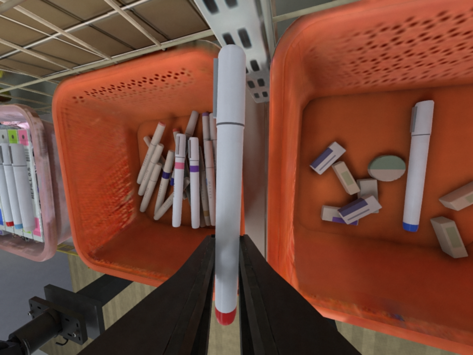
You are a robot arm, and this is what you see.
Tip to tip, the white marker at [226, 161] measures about 97 mm.
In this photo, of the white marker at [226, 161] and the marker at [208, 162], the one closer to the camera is the white marker.
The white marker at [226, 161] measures 13 mm across.
